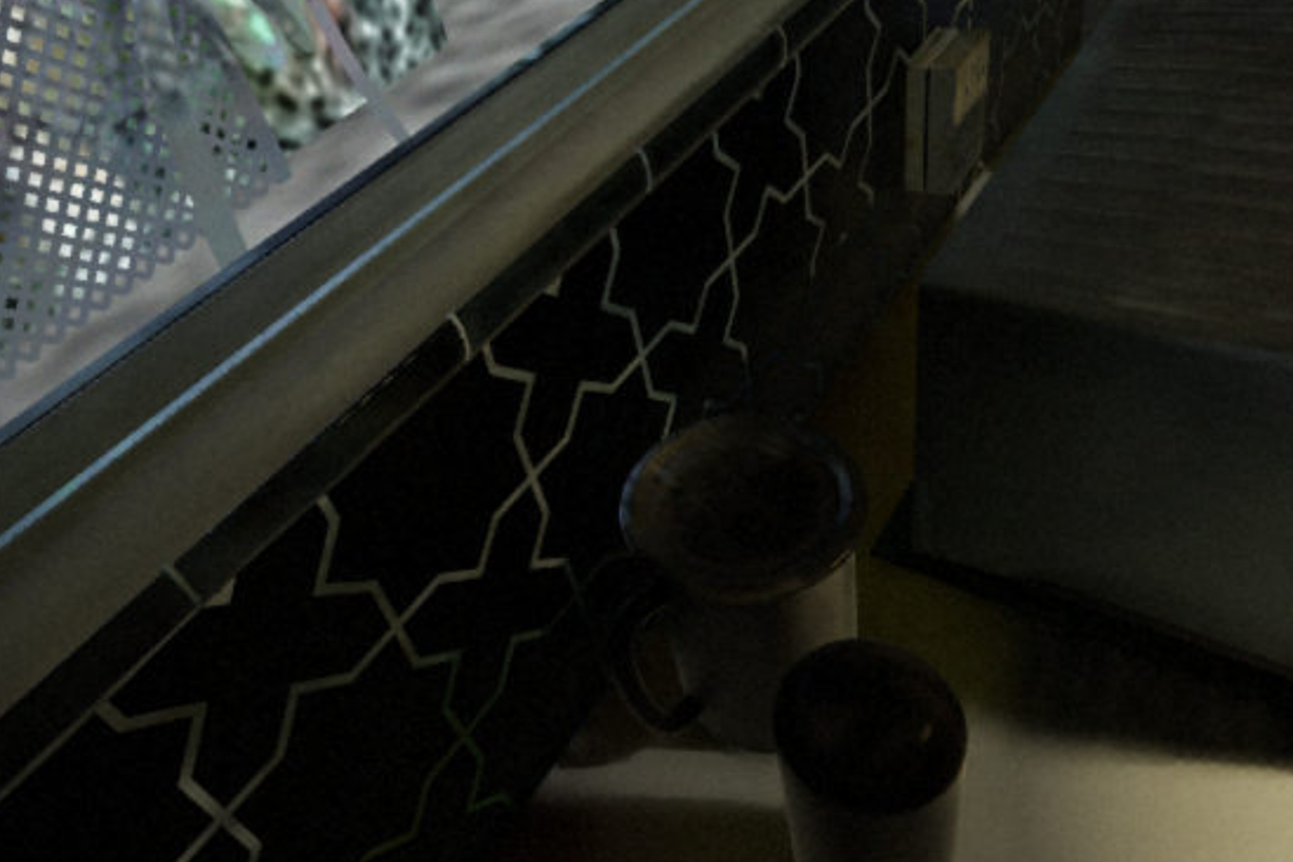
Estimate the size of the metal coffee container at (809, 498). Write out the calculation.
True span ≈ 13.1 cm
Opposite edges: (620, 508), (869, 508)
Span in pixels = 869 − 620 = 249 px
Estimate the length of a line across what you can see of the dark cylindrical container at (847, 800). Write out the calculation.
True span ≈ 7.3 cm
Opposite edges: (784, 800), (960, 800)
Span in pixels = 960 − 784 = 176 px
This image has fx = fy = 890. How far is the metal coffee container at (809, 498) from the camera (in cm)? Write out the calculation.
Depth = focal length × true span ÷ span in pixels = 890 × 13.1 ÷ 249 = 46.8 cm
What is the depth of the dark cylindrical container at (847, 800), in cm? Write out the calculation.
Depth = focal length × true span ÷ span in pixels = 890 × 7.3 ÷ 176 = 36.9 cm
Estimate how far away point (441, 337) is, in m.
0.40
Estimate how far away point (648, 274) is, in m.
0.52
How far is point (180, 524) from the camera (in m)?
0.34
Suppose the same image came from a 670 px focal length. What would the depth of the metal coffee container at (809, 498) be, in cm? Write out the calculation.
Depth = focal length × true span ÷ span in pixels = 670 × 13.1 ÷ 249 = 35.2 cm
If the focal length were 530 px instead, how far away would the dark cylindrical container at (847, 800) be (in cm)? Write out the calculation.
Depth = focal length × true span ÷ span in pixels = 530 × 7.3 ÷ 176 = 22.0 cm
